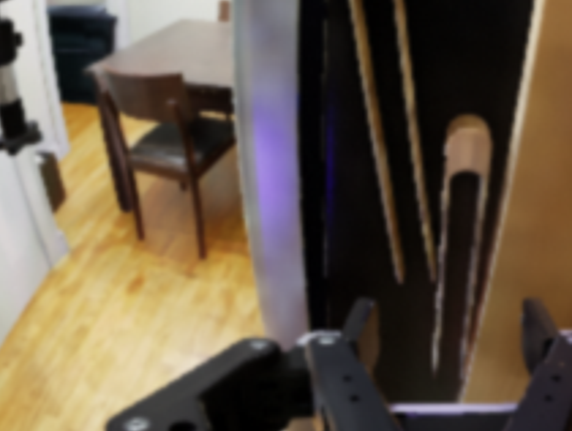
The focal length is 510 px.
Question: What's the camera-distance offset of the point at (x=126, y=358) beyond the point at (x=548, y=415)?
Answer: 1698 millimeters

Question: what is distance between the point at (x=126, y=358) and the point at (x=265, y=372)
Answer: 1817 millimeters

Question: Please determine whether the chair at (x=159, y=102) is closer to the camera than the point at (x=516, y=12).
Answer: No

